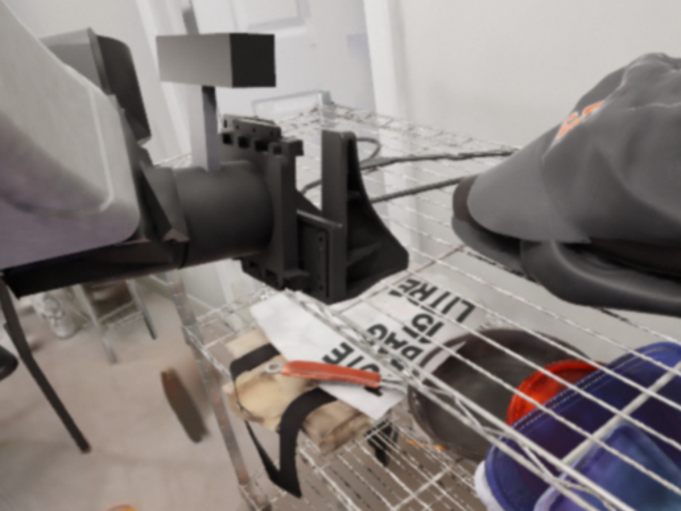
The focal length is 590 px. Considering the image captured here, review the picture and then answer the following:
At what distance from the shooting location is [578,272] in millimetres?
454

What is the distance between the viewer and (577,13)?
3.009ft

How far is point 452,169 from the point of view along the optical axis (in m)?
1.22

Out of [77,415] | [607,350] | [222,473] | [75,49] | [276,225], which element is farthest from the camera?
[77,415]

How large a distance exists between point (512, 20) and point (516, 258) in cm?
62.5

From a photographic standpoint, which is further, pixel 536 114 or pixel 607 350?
pixel 607 350

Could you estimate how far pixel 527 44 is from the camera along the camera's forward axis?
99.3 cm

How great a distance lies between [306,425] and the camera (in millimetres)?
800

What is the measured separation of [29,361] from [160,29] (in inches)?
40.31

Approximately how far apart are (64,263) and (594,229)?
1.210 ft

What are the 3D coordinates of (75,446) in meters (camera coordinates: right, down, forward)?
(-0.850, 0.617, 1.874)

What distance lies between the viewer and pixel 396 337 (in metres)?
0.92

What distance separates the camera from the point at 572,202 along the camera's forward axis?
0.46m

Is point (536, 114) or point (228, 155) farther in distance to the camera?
point (536, 114)

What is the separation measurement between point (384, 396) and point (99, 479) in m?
1.30

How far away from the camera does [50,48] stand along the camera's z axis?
0.926ft

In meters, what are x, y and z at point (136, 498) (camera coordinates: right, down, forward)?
(-0.579, 0.691, 1.645)
